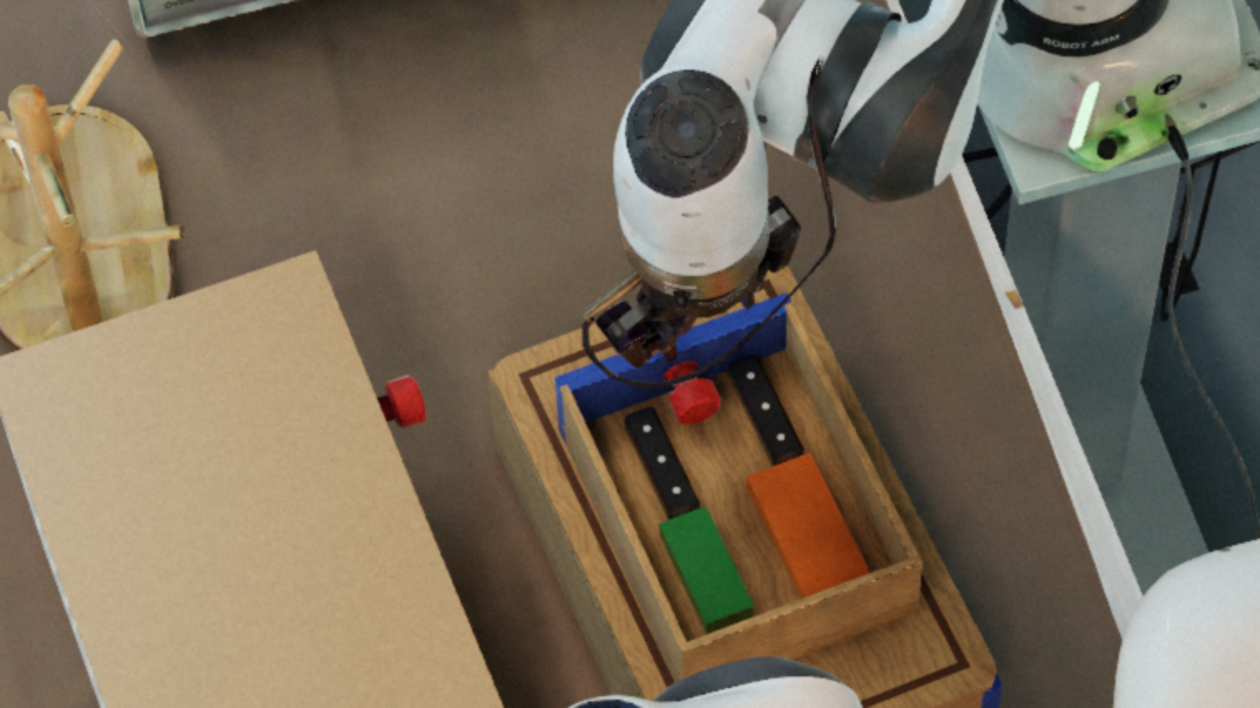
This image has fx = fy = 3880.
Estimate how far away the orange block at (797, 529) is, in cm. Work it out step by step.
Real span: about 4.6 cm
Endpoints: (773, 542), (837, 509)
Span in pixels = sqrt((837 - 773)^2 + (542 - 509)^2) = 72 px
Depth = focal length * real span / span in pixels = 3880 * 4.6 / 72 = 247.9 cm
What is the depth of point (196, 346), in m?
2.484
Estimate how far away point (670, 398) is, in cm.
253.5
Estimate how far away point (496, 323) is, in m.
2.767
